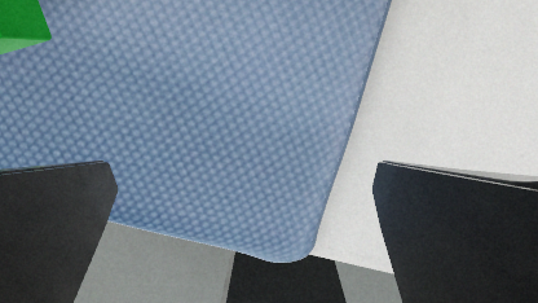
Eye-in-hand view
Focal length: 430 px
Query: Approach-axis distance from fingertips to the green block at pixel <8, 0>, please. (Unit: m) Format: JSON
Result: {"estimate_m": 0.087}
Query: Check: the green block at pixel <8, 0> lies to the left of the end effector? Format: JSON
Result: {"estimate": true}
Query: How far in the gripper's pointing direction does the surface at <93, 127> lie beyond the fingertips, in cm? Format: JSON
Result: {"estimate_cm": 11.7}
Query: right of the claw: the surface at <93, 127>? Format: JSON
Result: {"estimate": false}
